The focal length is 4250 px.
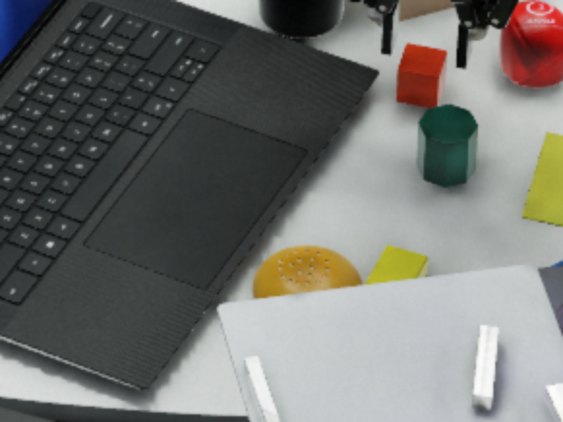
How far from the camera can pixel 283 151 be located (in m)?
2.861

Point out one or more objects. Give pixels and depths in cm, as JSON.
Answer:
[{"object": "red block", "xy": [426, 70], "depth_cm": 290.1}, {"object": "white bar", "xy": [484, 337], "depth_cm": 252.3}, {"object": "yellow wedge block", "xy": [562, 171], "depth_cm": 284.8}, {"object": "green octagonal block", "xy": [447, 148], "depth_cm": 283.4}]

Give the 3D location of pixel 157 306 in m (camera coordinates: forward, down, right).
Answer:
(2.751, 0.062, -0.080)

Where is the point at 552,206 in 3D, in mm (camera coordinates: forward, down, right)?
(2838, -3, 181)

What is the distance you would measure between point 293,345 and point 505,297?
137 millimetres

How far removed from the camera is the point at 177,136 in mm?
2870

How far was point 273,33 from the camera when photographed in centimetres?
297.0

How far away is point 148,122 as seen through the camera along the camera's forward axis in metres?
2.878

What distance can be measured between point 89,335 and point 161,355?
49mm

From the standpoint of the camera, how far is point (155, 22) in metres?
2.955

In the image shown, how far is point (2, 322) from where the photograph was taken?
2738 mm

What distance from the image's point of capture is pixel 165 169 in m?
2.846

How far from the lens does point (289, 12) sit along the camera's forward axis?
294.5 cm
